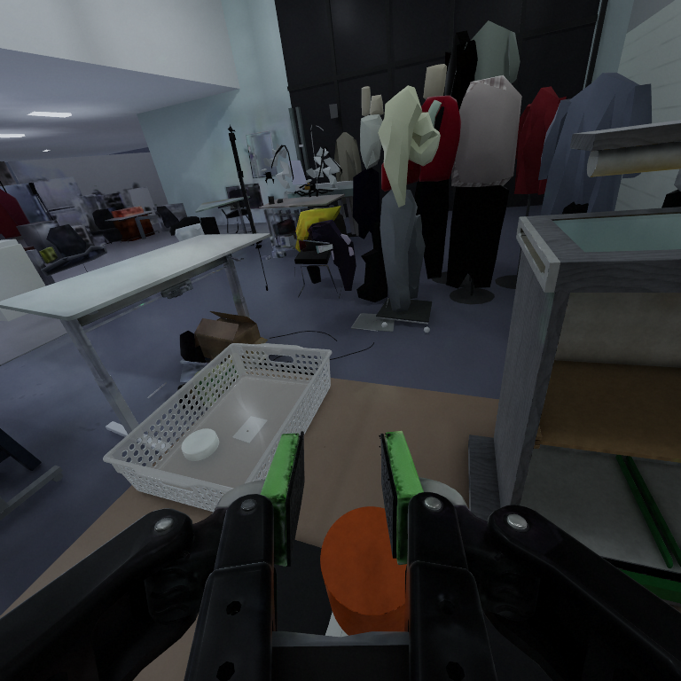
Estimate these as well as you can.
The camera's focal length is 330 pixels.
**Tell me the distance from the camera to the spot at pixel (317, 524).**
387 mm or so.

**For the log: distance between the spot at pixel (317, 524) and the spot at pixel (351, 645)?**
Somewhere around 371 mm.

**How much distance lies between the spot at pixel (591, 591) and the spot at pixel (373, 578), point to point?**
approx 142 mm

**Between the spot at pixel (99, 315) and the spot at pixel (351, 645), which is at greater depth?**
The spot at pixel (99, 315) is more distant.

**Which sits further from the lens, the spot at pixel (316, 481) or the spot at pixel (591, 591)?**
The more distant is the spot at pixel (316, 481).

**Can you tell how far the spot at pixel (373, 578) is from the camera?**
Depth: 175 mm.

